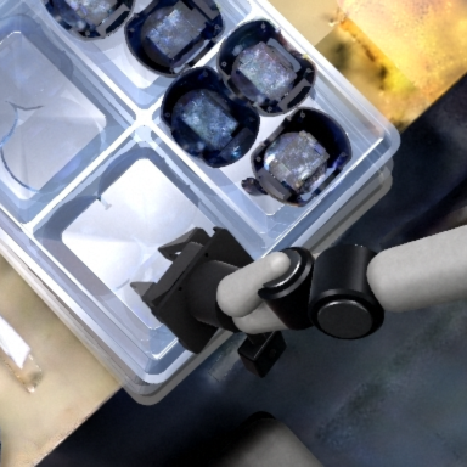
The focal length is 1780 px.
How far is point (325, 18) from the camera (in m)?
1.978
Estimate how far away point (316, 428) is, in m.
2.649
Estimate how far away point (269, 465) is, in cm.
244.3
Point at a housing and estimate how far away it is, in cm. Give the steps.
Location: (254, 63)
Opposite edges: (228, 34), (301, 103)
Size in the image = √((301 − 228)² + (103 − 34)²) = 100 px
Physical size ≈ 10.4 cm
Depth = focal length × physical size ÷ size in the image = 1780 × 10.4 ÷ 100 = 185.1 cm
